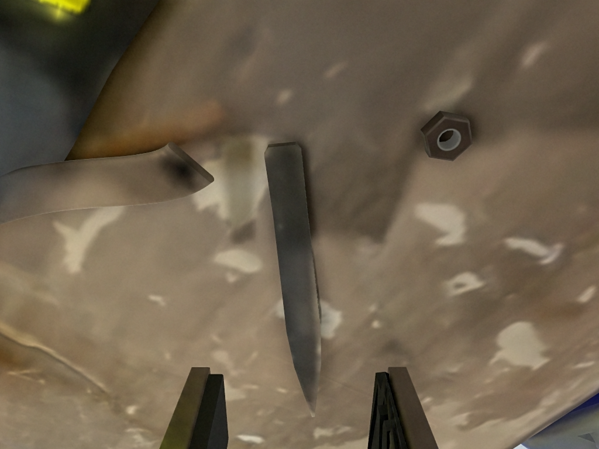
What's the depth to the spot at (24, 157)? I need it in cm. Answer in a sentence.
It's about 11.0 cm away.

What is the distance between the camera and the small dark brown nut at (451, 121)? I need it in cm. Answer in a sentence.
It's about 11.4 cm away.

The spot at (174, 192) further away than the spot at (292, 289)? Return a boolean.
False

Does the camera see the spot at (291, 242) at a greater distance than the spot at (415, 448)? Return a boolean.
True

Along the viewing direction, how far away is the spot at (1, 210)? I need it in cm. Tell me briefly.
About 11.6 cm from the camera.

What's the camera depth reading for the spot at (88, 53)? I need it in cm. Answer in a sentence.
I'd estimate 10.1 cm.

